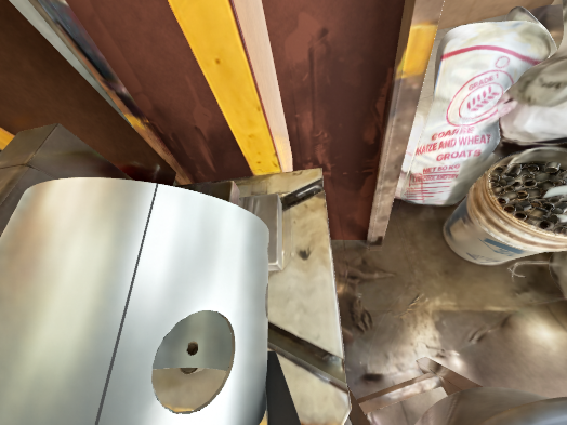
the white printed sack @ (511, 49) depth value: 22.0 in
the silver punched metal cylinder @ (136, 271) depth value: 2.0 in
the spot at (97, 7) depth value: 19.6 in
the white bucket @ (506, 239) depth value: 25.4 in
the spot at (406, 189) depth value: 37.4 in
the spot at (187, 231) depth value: 2.4 in
